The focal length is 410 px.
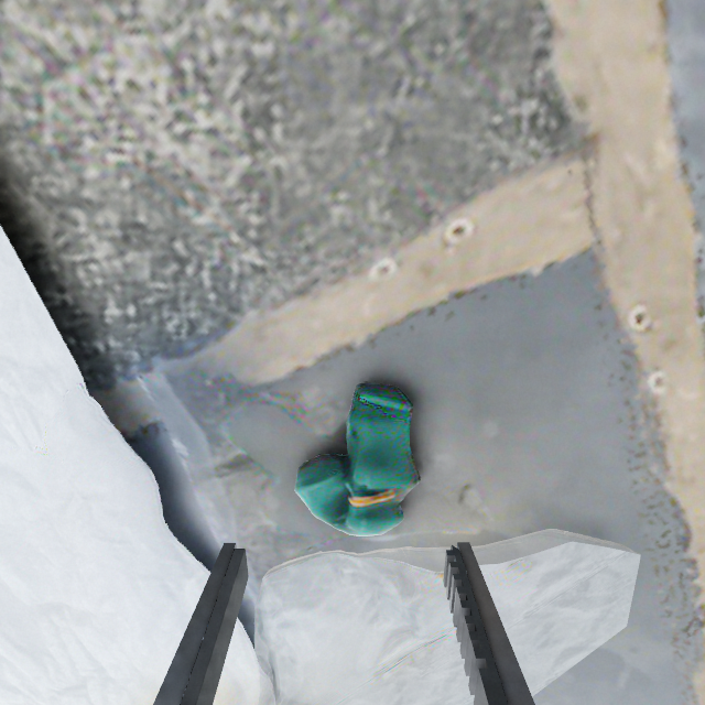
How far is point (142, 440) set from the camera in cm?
15.6

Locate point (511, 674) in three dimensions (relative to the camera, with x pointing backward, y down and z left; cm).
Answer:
(-8.6, 6.7, -3.3)

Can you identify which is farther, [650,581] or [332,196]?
[650,581]

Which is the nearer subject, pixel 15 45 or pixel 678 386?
pixel 15 45

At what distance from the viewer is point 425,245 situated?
0.131 meters

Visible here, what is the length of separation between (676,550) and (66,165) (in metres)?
0.266

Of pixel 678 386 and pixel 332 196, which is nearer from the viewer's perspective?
pixel 332 196

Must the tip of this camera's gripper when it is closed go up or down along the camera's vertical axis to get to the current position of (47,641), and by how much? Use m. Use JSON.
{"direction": "down", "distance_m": 0.066}

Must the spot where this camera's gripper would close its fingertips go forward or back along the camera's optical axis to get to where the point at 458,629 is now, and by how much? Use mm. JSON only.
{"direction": "back", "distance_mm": 17}

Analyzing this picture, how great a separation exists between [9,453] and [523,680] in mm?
177

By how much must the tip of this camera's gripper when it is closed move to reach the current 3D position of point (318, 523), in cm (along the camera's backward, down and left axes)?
(-4.7, 0.8, 1.2)

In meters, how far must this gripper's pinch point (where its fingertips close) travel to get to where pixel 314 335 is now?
0.072

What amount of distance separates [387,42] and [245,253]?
7.2 centimetres

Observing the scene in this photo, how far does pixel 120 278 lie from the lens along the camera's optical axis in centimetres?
13.5

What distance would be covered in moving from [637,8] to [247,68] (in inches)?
4.21

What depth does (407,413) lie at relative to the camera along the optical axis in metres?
0.143

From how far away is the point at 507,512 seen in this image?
0.544ft

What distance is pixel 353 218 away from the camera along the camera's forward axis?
0.422 ft

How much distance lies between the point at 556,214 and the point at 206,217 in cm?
10.9

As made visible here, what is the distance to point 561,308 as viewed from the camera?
138 mm

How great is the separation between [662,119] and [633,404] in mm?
93

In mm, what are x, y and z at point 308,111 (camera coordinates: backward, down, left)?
(-119, -70, 13)

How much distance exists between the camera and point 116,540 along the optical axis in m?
0.151

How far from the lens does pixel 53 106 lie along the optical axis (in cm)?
11.9

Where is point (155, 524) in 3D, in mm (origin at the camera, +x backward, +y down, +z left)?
(-151, 63, 72)

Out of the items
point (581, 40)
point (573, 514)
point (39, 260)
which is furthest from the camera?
point (573, 514)

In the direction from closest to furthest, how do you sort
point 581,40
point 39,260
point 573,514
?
point 581,40, point 39,260, point 573,514
